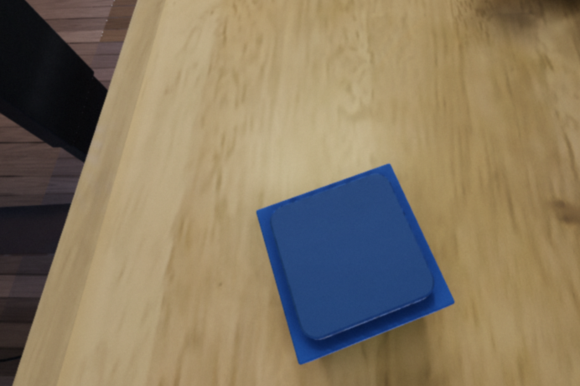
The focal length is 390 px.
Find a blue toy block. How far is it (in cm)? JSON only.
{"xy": [358, 236], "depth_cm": 7.8}
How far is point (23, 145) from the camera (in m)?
1.228
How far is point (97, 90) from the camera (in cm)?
49.6
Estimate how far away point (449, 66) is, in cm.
14.8
